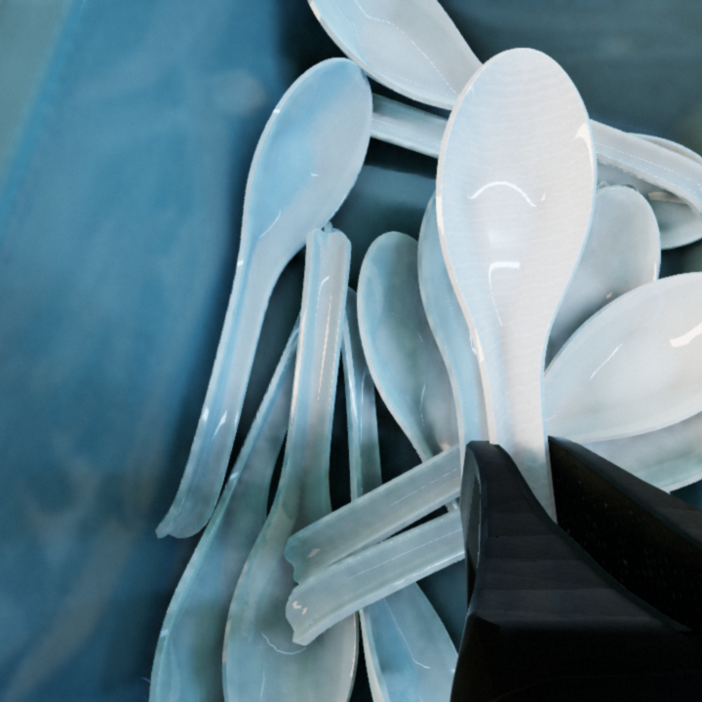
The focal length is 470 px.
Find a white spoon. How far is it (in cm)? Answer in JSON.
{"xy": [525, 199], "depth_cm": 12.6}
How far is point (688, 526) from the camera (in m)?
0.075
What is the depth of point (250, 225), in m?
0.149
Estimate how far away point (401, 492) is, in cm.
14.3
